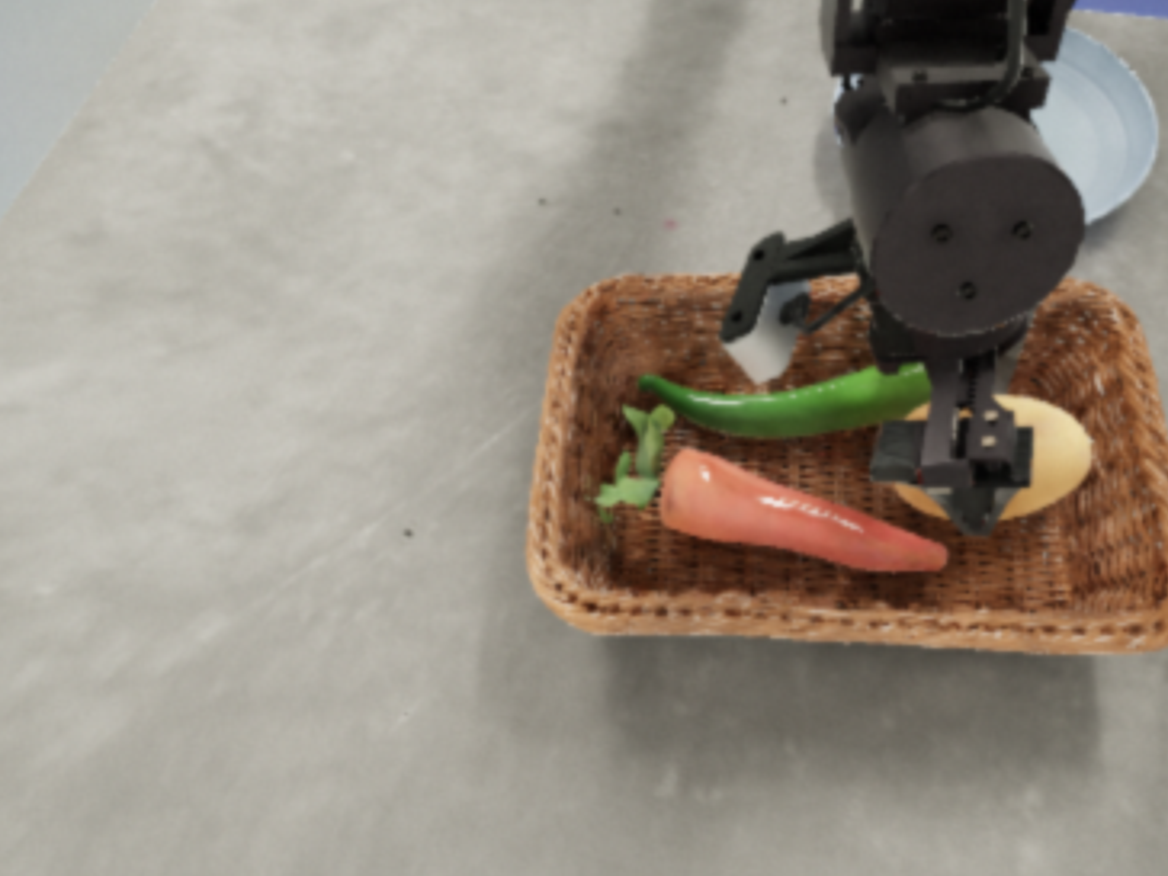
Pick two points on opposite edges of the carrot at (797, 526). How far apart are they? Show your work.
True span ~ 13.2 cm
Endpoints: (664, 482), (930, 571)
Span in pixels = sqrt((930 - 664)**2 + (571 - 482)**2) = 280 px
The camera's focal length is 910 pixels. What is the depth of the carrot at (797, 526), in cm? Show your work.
Depth = focal length * true span / span in pixels = 910 * 13.2 / 280 = 42.9 cm
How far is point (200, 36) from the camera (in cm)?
69.8
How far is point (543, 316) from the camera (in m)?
0.556
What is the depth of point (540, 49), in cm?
66.4
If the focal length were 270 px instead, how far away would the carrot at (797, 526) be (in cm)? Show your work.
Depth = focal length * true span / span in pixels = 270 * 13.2 / 280 = 12.7 cm
